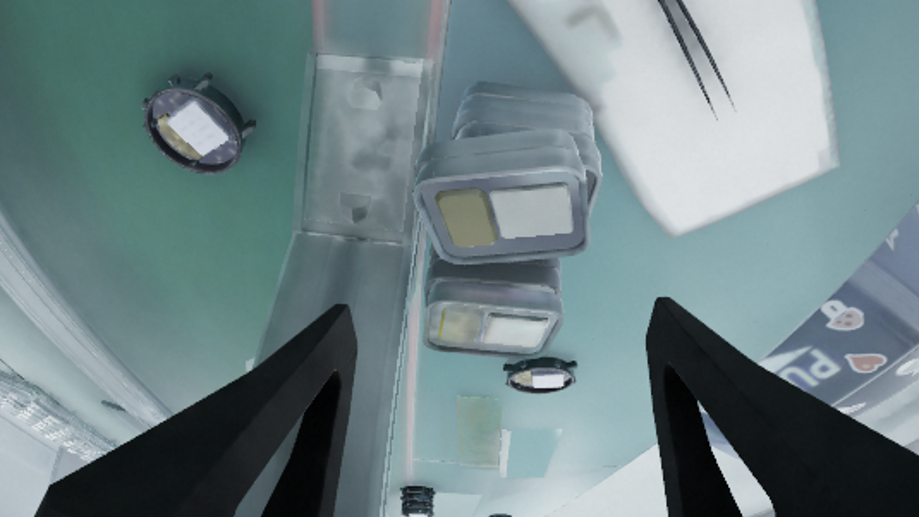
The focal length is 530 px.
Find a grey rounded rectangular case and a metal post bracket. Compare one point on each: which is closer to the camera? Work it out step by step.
Grey rounded rectangular case: pixel (456, 215), depth ≈ 13.8 cm
Metal post bracket: pixel (358, 141), depth ≈ 16.5 cm
Comparison: 13.8 < 16.5
Answer: grey rounded rectangular case
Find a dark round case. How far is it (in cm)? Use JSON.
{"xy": [213, 129], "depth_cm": 17.2}
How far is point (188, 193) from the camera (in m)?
0.213
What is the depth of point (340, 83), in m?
0.162
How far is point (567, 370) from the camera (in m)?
0.311
